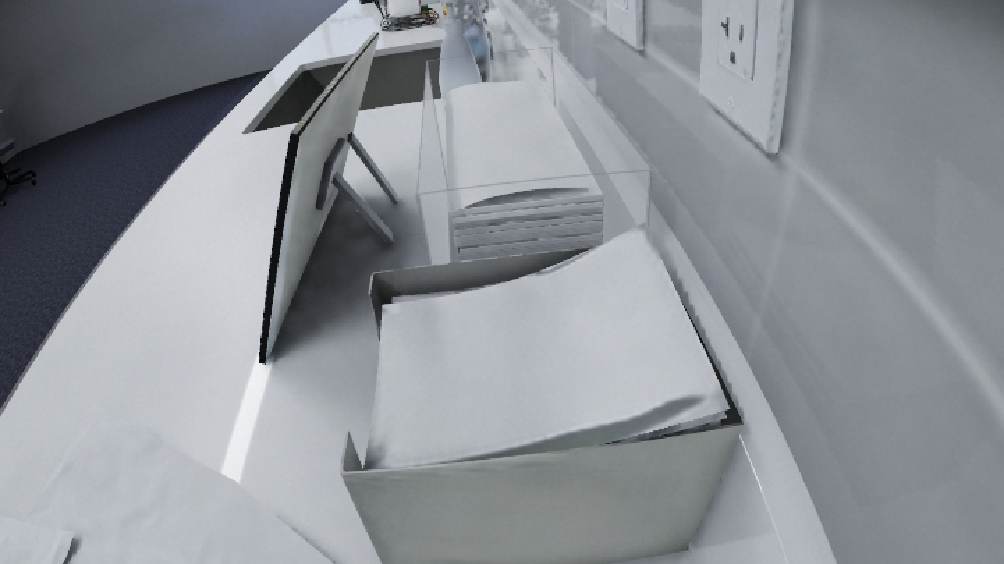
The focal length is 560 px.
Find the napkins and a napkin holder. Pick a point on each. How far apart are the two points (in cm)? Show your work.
Napkins: at (496, 376), depth ~ 26.5 cm
Napkin holder: at (582, 496), depth ~ 22.9 cm
Gap across the image ~ 6.1 cm
Depth gap = 26.5 - 22.9 = 3.6 cm
Straight-line distance = sqrt(gap across the image**2 + depth gap**2) = sqrt(6.1**2 + 3.6**2) = 7.1 cm
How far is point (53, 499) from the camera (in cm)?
35.7
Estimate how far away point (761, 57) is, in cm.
16.6
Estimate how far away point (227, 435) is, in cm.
38.8
